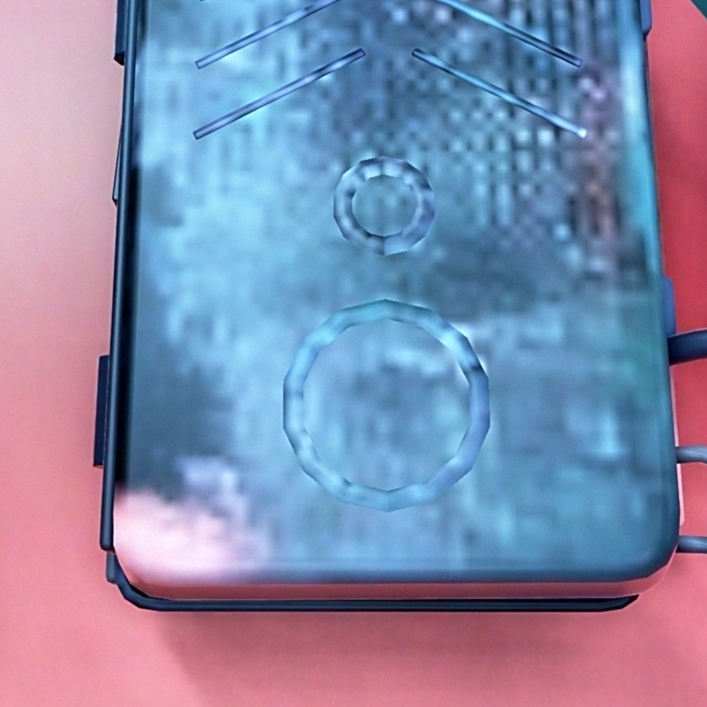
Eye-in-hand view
The spot at (595, 109) is at a depth of 0.166 m.
Given the spot at (581, 262) and the spot at (659, 693), the farther one from the lens is the spot at (659, 693).
The straight-line distance between the spot at (651, 382) and the spot at (659, 693) is 0.067 m.
From the viewpoint of this photo, the spot at (667, 444) is 0.153 m away.
Relative to the camera, the spot at (202, 665) sits at a depth of 0.193 m.
From where the picture was taken, the spot at (651, 382) is about 0.155 m away.
